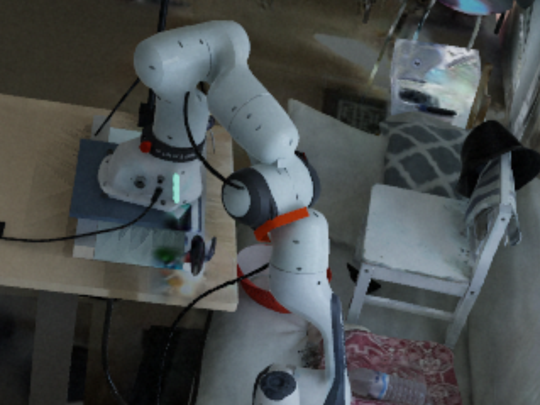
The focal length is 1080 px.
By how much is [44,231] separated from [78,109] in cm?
45.0

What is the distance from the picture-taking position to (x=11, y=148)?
241.9cm

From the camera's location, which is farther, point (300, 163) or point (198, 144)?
point (198, 144)

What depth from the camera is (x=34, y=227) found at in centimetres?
223.4

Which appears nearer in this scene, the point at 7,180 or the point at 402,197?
the point at 7,180

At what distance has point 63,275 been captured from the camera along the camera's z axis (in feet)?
7.038

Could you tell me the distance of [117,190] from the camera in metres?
2.291

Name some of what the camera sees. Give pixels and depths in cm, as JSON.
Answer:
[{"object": "striped towel", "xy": [479, 202], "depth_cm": 242.6}, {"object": "clear plastic bottle", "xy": [405, 392], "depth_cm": 238.8}, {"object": "white chair", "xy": [425, 227], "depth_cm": 261.6}]

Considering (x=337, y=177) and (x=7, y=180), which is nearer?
(x=7, y=180)

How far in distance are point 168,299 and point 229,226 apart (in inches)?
10.64

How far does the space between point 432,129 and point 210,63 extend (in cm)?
102.2

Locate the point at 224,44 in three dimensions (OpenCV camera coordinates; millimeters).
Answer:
(-89, -307, 2116)

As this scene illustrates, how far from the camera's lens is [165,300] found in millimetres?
2167

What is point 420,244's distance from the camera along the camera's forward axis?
8.447 ft

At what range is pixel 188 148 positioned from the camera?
7.331 ft

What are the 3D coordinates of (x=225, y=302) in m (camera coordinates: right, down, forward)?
(-0.089, 0.202, 2.180)

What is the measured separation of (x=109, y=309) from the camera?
2224 mm

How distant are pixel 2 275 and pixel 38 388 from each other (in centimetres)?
39.2
